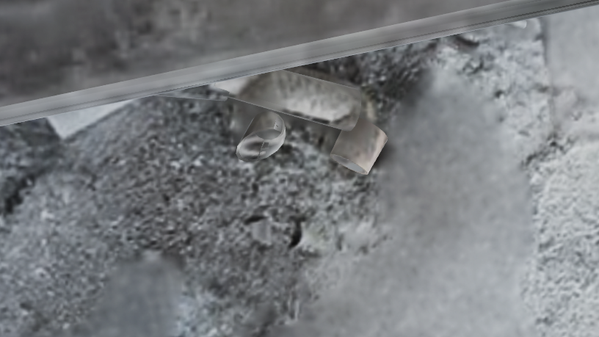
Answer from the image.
The camera's distance to the small pipe fitting located at (x=357, y=152) comes out to 96 cm.
The z-distance from the camera to the spot at pixel (x=189, y=66) is 24 cm.
The depth of the small grey fitting located at (x=249, y=145) is 92 cm.
The spot at pixel (x=316, y=114) appears at a camera distance of 95 cm.
The spot at pixel (x=95, y=73) is at a depth of 24 cm.
